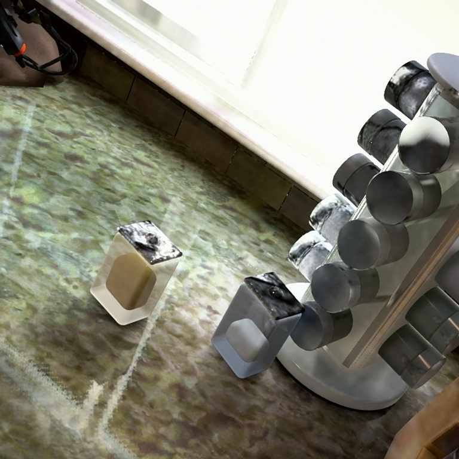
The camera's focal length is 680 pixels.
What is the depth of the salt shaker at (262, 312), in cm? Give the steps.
Physical span ~ 10.2 cm
Opposite edges: (229, 366), (282, 282)
Span in the image = sqrt((282 - 229)**2 + (366 - 282)**2) = 99 px
Depth = focal length * physical span / span in the image = 680 * 10.2 / 99 = 70.1 cm
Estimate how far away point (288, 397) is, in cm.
69.6
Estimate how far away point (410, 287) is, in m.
0.650
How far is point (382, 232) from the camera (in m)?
0.610
